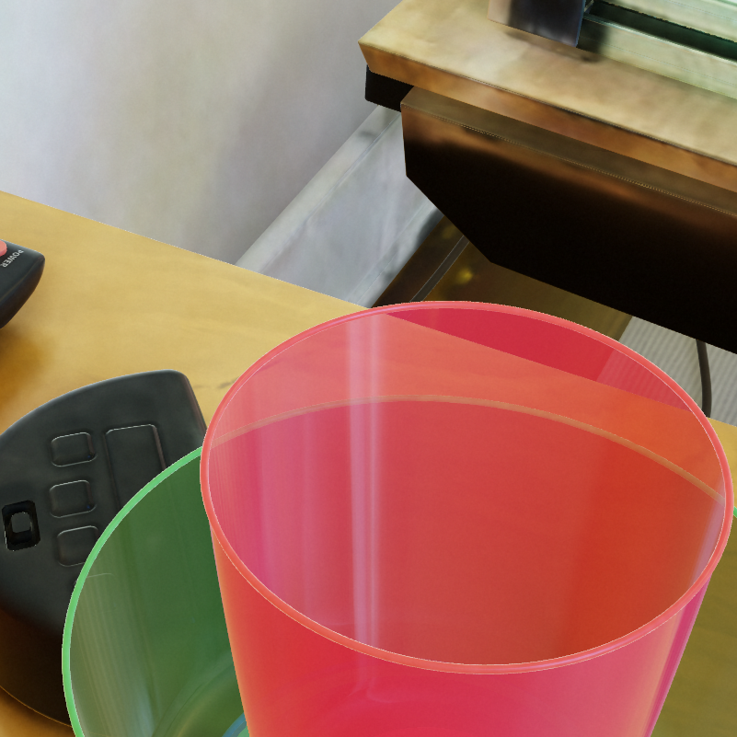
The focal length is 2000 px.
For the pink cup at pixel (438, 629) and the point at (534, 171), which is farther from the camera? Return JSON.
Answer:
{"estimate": "point at (534, 171)"}
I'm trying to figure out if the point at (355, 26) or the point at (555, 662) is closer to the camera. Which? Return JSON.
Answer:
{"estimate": "point at (555, 662)"}
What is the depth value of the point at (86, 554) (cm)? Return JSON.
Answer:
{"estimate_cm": 45.4}
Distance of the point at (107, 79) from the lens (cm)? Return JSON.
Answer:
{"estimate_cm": 129.1}
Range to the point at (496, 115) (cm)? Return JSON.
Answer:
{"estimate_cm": 77.6}
